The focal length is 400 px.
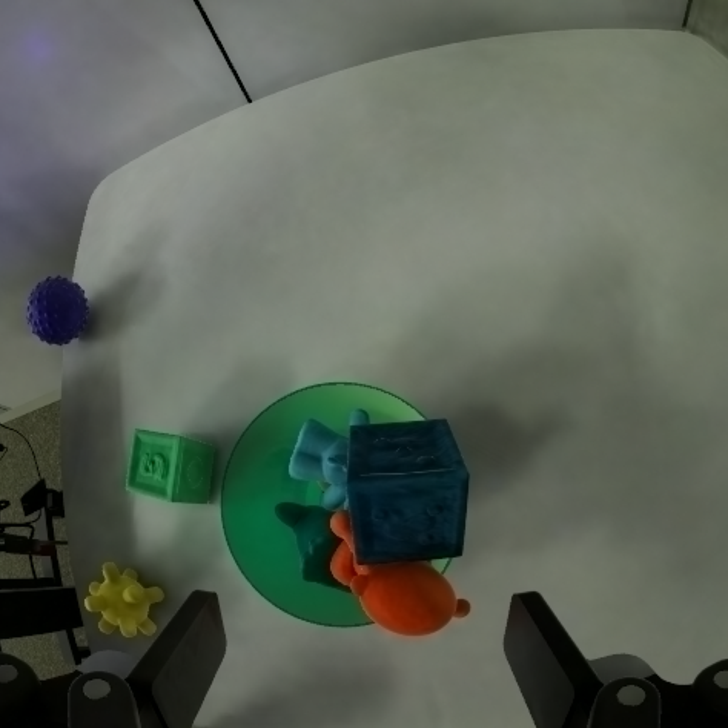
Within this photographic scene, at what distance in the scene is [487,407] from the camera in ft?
1.013

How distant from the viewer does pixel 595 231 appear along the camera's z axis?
0.336 metres

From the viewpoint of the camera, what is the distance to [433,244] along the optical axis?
14.40 inches

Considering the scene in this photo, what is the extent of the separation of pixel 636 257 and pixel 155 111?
2.195 ft

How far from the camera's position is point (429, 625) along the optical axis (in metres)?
0.159

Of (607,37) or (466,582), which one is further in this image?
(607,37)

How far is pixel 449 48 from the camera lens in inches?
18.85

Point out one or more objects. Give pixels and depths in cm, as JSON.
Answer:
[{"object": "purple ball", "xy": [60, 298], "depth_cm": 37.2}, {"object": "yellow toy", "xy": [117, 605], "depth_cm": 26.0}, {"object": "dark green toy", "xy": [311, 519], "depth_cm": 25.3}, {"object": "orange toy", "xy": [409, 602], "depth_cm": 16.2}, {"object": "dark blue cube", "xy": [397, 513], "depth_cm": 17.6}, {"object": "green cube", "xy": [148, 475], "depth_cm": 29.3}]

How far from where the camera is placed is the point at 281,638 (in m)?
0.279

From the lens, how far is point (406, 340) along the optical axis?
34.1cm

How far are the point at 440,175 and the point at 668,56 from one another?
0.552m

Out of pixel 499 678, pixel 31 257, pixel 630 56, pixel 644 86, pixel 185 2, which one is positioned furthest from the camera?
pixel 31 257

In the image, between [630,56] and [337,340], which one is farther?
[630,56]

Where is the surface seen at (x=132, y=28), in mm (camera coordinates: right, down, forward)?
(-312, -436, 339)

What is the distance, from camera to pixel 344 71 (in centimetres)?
49.9

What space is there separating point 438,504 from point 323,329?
22.0 cm

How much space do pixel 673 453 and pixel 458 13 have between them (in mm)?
637

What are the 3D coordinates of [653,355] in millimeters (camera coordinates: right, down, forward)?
(251, -4, 289)
